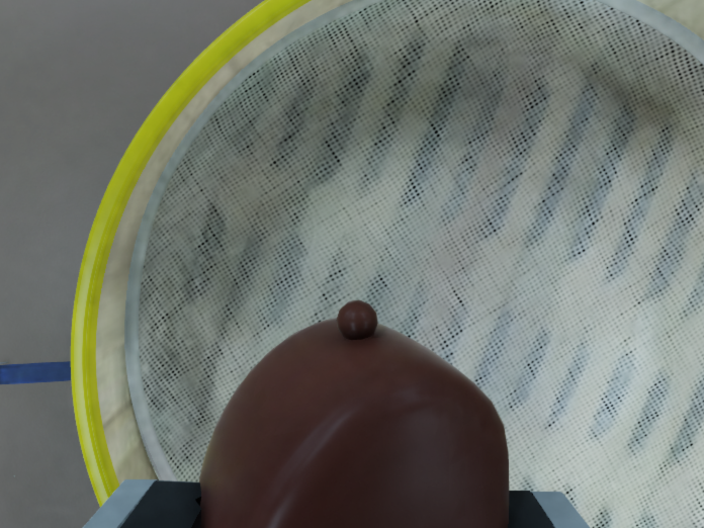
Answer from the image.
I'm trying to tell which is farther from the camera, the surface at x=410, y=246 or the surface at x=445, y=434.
The surface at x=410, y=246
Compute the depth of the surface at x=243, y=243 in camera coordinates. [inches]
Roughly 6.8 inches
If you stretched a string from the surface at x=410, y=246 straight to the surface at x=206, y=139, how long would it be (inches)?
Roughly 2.8 inches
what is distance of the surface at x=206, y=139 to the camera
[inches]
Roughly 6.3 inches
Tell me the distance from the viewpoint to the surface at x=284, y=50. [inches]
Roughly 6.1 inches
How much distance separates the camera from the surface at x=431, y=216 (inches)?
Roughly 6.7 inches
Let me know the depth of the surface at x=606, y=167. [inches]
Roughly 6.7 inches
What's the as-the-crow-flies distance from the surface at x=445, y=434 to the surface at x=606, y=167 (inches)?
Roughly 5.3 inches
